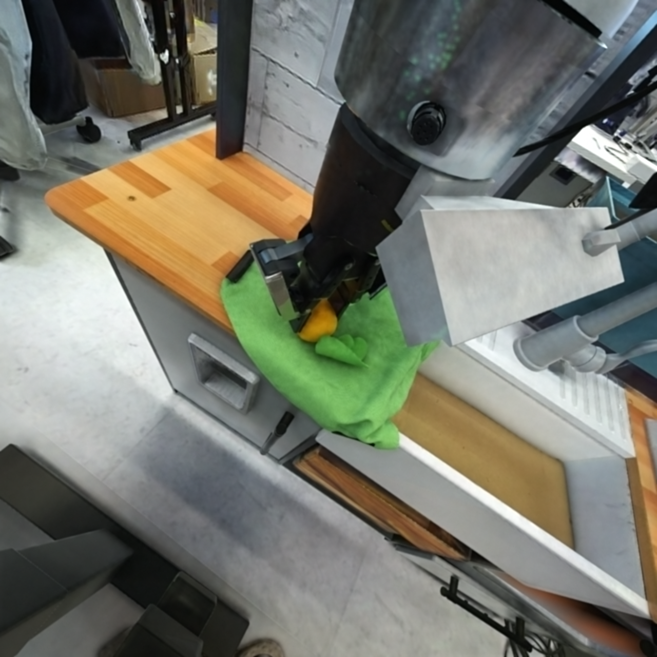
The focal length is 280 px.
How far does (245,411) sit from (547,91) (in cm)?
49.8

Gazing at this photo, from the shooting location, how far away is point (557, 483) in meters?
0.40

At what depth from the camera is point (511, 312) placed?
9.0 centimetres

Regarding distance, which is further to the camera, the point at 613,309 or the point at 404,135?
the point at 613,309

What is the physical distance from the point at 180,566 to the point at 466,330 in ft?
2.61

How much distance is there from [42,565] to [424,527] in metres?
0.59

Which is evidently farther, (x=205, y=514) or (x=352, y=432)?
(x=205, y=514)

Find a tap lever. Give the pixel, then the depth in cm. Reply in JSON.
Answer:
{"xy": [601, 358], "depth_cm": 32.8}

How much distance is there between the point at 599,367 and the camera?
0.33m

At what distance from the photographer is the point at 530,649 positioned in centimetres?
55.7

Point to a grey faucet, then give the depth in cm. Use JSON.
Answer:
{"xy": [640, 304], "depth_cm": 27.3}

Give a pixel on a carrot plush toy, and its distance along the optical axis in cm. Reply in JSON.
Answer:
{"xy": [344, 351], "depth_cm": 26.0}

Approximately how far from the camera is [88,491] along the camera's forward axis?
60.5 centimetres

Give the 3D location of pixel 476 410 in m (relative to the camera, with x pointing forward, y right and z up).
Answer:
(0.435, 0.229, -0.127)

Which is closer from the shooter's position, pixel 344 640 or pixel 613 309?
pixel 613 309

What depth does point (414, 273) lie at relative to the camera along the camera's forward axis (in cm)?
8.1

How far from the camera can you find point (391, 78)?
9.4 centimetres

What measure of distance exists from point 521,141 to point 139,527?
2.778 feet

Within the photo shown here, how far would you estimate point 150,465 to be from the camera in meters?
0.66

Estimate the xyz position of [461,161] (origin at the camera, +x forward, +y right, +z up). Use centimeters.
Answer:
(10.7, 5.0, 6.3)
